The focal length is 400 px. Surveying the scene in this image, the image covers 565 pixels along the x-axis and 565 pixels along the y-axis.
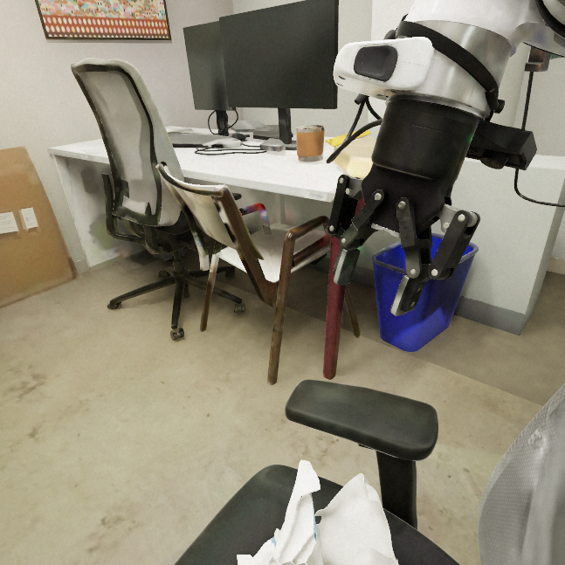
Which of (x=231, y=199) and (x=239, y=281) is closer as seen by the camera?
(x=231, y=199)

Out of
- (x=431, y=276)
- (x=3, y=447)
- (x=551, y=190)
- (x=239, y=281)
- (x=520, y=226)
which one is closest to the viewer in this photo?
(x=431, y=276)

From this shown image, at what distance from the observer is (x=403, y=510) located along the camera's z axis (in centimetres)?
62.7

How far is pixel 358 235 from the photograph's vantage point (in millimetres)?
386

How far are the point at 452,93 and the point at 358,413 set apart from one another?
18.05 inches

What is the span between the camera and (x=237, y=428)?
130.9cm

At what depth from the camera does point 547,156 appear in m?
1.546

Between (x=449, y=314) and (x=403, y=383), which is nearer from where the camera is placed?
(x=403, y=383)

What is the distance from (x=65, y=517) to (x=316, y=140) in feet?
4.534

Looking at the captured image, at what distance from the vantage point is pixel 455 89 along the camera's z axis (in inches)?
11.45

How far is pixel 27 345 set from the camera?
1804mm

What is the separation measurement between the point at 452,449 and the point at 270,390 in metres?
0.630

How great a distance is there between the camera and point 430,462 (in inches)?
45.43

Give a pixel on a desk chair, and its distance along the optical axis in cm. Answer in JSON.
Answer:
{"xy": [147, 146], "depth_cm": 148.2}

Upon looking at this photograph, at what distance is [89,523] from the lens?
3.432ft

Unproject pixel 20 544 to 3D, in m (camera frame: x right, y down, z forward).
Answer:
(-0.673, 0.674, 1.006)

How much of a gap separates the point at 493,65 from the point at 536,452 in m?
0.325

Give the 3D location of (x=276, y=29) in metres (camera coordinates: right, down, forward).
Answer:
(-0.022, -0.944, 1.548)
